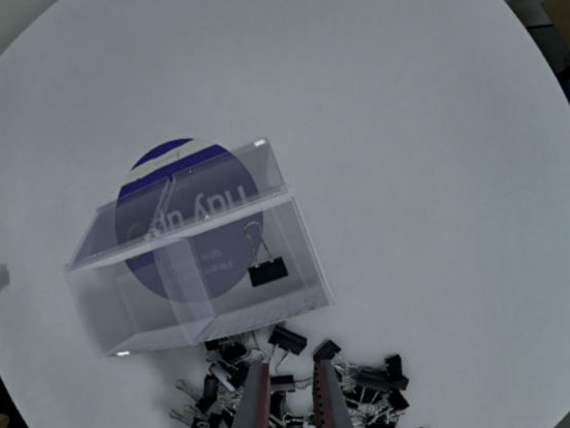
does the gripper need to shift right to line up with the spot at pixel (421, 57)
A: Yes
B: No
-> A
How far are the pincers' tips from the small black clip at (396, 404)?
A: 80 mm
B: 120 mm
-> B
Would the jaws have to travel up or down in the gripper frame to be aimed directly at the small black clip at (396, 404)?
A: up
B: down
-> B
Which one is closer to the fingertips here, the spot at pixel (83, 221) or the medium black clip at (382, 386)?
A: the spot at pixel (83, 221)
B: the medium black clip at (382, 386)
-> B
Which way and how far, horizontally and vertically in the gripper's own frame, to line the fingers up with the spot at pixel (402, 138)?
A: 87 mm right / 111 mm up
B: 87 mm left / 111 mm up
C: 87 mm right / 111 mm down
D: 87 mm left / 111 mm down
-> A
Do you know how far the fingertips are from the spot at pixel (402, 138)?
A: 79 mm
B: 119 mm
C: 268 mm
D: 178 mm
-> D
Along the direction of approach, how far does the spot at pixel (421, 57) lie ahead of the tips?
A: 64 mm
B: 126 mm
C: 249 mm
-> B
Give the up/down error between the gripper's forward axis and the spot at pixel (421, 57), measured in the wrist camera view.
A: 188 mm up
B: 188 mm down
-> A
